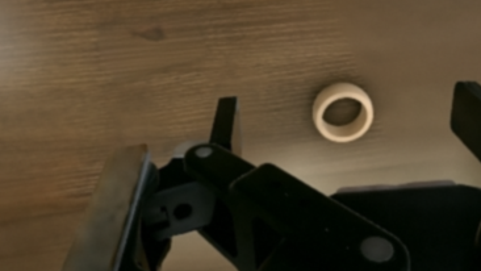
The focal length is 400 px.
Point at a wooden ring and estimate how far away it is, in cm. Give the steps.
Position in the image: (364, 124)
Opposite edges: (313, 112), (373, 112)
Apparent size = 373 - 313 = 60 px
Physical size ~ 4.2 cm
Distance from the camera = focal length * physical size / apparent size = 400 * 4.2 / 60 = 28.0 cm
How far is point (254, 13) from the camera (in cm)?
26.0
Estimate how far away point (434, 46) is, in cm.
27.8
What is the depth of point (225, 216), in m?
0.117
